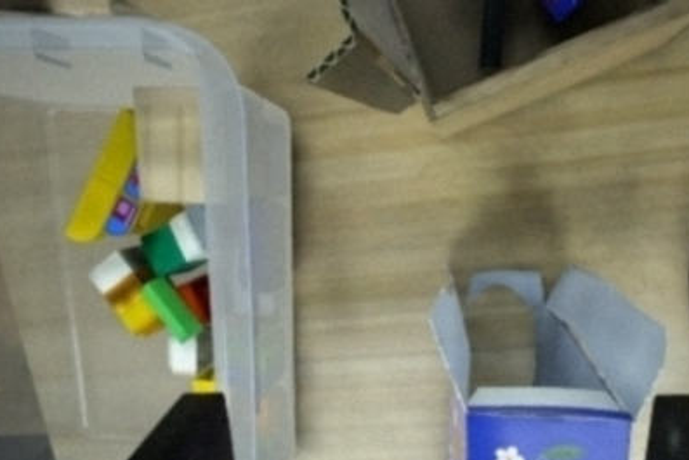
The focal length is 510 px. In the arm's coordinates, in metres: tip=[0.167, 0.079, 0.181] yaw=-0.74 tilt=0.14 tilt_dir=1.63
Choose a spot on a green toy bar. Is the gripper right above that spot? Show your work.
Green toy bar: at (181, 311)
Where the gripper would land: (463, 243)
Gap right in the image ≈ -0.200 m
Gap up in the image ≈ -0.045 m
Image right, in the arm's axes = (cos(yaw), sin(yaw)) = (cos(-0.74), sin(-0.74)) = (0.738, -0.674)
Image up, in the arm's axes = (-sin(yaw), cos(yaw)) = (0.674, 0.738)
Move = gap right · image right + gap up · image up = -0.200 · (0.738, -0.674) + (-0.045) · (0.674, 0.738) = (-0.178, 0.102) m
Target = tip + move = (0.167, 0.079) + (-0.178, 0.102) = (-0.011, 0.181) m
Distance to move = √((-0.178)² + 0.102²) = 0.205 m
Lined up (within 0.02 m)? 0.205 ≥ 0.02, so no
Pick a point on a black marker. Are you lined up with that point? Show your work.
Black marker: at (492, 37)
Where the gripper would land: (463, 243)
Gap right in the image ≈ 0.017 m
Gap up in the image ≈ 0.136 m
Image right, in the arm's axes = (cos(yaw), sin(yaw)) = (cos(-0.74), sin(-0.74)) = (0.738, -0.674)
Image up, in the arm's axes = (-sin(yaw), cos(yaw)) = (0.674, 0.738)
Move = gap right · image right + gap up · image up = 0.017 · (0.738, -0.674) + 0.136 · (0.674, 0.738) = (0.104, 0.089) m
Target = tip + move = (0.167, 0.079) + (0.104, 0.089) = (0.271, 0.168) m
Distance to move = √(0.104² + 0.089²) = 0.137 m
Lined up (within 0.02 m)? 0.137 ≥ 0.02, so no
